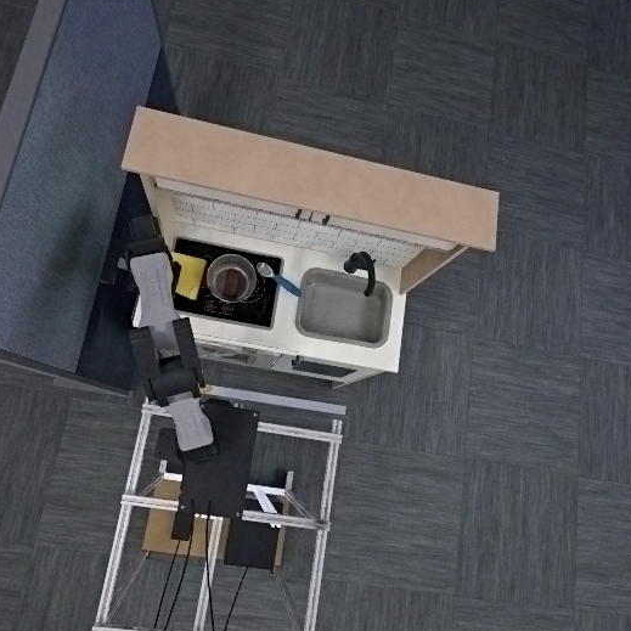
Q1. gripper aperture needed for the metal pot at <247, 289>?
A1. 0.120 m.

